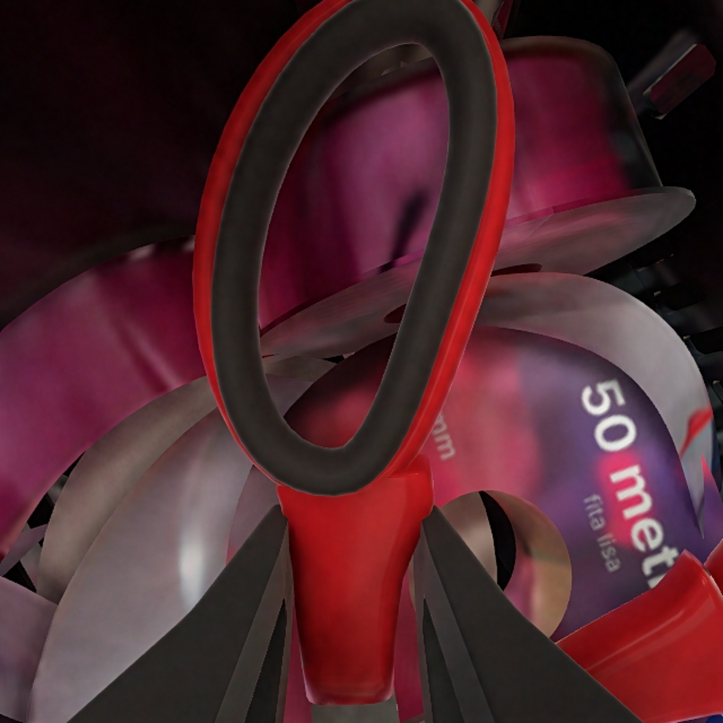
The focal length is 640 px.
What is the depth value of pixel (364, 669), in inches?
Close to 3.9 in.
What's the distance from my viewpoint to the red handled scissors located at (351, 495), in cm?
Looks like 9.6 cm.
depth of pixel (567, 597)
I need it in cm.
The depth is 13.0 cm.
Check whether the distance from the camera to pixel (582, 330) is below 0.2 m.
Yes
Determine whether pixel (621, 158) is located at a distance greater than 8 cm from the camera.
Yes
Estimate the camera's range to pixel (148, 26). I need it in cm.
Estimated at 8.7 cm.
